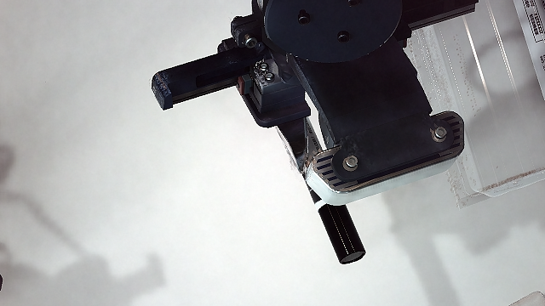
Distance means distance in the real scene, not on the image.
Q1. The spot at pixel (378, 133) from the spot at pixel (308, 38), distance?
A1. About 7.8 centimeters.

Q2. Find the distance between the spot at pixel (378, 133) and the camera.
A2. It's roughly 89.4 centimeters from the lens.

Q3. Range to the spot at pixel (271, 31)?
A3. The camera is 83.3 centimeters from the spot at pixel (271, 31).

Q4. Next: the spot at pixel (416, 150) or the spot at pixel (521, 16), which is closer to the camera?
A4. I'd say the spot at pixel (416, 150).

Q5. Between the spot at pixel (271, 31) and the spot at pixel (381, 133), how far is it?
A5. Around 9.1 centimeters.

